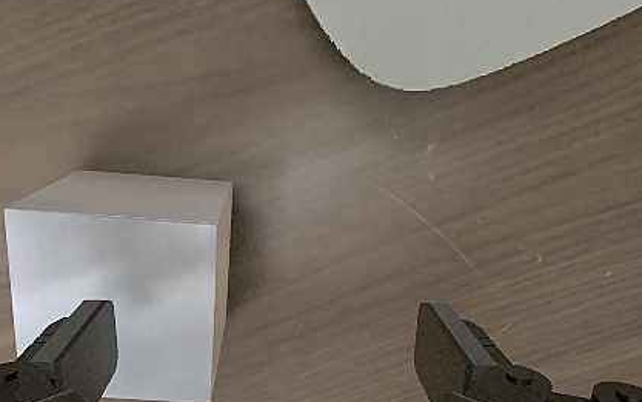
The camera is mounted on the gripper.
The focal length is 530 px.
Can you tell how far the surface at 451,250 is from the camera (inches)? The surface at 451,250 sits about 9.5 inches away.
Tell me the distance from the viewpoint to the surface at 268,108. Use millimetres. I'd estimate 219 millimetres.
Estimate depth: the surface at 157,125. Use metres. It's 0.217 metres away.
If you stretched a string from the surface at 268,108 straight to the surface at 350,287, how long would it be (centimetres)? Just about 8.8 centimetres.
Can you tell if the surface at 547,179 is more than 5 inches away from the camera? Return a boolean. true
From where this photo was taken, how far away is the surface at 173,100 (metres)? I'd estimate 0.215 metres.
